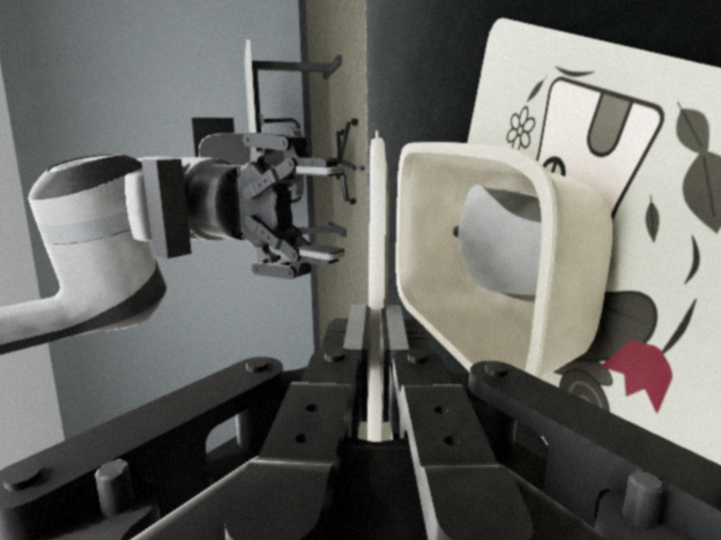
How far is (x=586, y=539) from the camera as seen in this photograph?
0.07 metres

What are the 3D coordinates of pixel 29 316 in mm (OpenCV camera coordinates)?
(-317, 45, 449)

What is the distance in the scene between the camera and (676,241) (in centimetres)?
18.2

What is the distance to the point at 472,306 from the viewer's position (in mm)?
316

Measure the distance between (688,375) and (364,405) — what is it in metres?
0.14

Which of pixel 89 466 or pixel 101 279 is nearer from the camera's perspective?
pixel 89 466

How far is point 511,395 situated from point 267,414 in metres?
0.06

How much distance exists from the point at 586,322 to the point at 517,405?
0.448 ft

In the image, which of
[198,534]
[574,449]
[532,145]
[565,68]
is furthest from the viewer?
[532,145]

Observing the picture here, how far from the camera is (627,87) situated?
199 mm

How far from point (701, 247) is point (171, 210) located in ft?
1.32

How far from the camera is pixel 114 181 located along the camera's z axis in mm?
468

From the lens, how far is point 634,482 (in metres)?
0.07

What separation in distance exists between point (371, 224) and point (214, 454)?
0.258 ft

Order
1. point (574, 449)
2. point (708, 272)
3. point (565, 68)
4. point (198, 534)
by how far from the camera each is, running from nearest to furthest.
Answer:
1. point (198, 534)
2. point (574, 449)
3. point (708, 272)
4. point (565, 68)

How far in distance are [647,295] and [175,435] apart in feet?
0.63

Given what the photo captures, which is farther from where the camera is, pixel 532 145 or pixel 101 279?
pixel 101 279

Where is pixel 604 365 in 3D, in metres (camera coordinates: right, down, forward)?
(0.118, 0.046, 0.224)

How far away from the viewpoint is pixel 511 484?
0.06 metres

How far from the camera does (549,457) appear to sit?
0.09 m

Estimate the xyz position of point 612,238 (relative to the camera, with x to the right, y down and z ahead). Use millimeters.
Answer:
(116, -15, 213)

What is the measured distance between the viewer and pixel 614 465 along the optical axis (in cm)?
8.2

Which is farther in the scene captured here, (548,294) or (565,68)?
(565,68)
